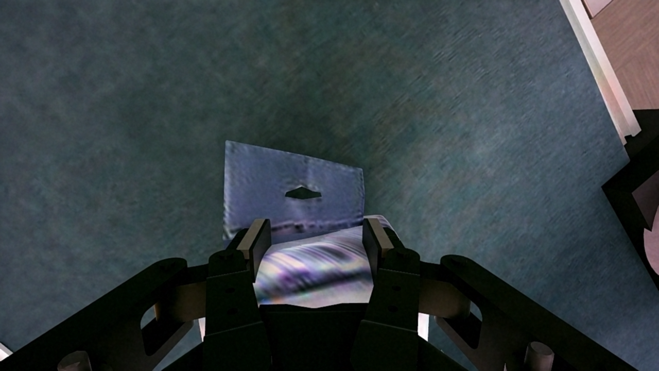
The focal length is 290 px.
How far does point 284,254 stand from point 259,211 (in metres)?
0.04

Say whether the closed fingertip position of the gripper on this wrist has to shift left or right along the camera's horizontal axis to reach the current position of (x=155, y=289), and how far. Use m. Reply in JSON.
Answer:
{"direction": "left", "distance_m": 0.045}

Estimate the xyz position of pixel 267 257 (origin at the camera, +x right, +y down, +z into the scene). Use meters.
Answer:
(-0.028, 0.032, 0.132)

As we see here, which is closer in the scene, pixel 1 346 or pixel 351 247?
pixel 351 247

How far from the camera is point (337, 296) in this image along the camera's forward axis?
0.393 ft

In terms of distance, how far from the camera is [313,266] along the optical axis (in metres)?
0.13

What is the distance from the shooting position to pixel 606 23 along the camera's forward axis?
40.90 inches

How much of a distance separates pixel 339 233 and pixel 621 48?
1484mm

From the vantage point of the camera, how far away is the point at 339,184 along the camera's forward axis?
18.9cm

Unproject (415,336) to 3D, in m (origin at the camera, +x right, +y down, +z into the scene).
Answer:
(0.017, 0.031, 0.060)

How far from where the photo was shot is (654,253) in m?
0.27

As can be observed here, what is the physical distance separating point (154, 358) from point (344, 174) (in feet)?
0.45

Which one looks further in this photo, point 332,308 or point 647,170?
point 647,170

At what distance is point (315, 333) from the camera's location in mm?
71

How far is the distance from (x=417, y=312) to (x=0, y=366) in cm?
9.0

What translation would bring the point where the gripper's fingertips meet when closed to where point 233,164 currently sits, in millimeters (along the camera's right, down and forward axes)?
(-48, -39, 15)

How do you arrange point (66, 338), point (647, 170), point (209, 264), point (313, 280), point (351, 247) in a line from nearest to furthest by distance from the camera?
point (66, 338), point (209, 264), point (313, 280), point (351, 247), point (647, 170)

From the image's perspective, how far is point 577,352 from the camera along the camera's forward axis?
65mm

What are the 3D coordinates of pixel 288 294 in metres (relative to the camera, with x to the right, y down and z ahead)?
(-0.016, 0.043, 0.116)

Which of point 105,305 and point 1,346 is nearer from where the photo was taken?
point 105,305

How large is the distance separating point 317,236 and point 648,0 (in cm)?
159.6

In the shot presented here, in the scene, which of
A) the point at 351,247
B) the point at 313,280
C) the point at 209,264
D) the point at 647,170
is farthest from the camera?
the point at 647,170

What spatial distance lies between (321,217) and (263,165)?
4.6 centimetres

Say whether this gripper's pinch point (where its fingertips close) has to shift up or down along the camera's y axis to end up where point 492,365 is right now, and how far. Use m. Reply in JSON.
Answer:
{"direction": "down", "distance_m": 0.023}

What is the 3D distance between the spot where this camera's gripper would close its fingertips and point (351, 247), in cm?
1.8

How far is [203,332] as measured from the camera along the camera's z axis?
11.0 cm

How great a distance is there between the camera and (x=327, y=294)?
0.12m
